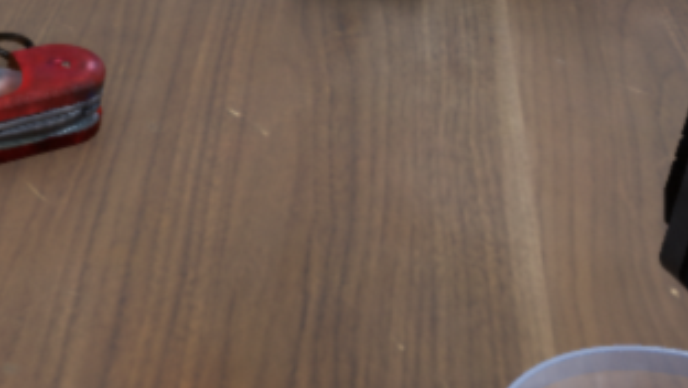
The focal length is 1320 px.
Estimate the real-world distance between the spot at pixel (298,16) and the spot at pixel (217,82). ~0.081 m
From where this photo was taken, how far away is the spot at pixel (217,82)? ~0.537 m
The spot at pixel (448,157) — depth? ~0.512 m
